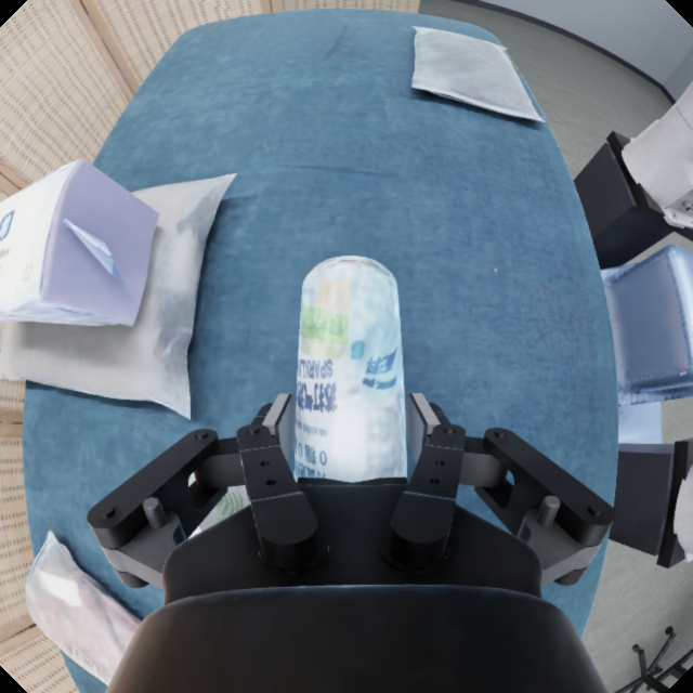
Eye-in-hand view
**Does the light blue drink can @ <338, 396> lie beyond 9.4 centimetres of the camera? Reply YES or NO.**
YES.

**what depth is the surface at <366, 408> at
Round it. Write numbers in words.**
Fourteen centimetres.

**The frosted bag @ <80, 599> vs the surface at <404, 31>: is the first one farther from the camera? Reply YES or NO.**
NO.

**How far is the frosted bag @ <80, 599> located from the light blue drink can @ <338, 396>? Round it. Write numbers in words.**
Thirty-six centimetres.

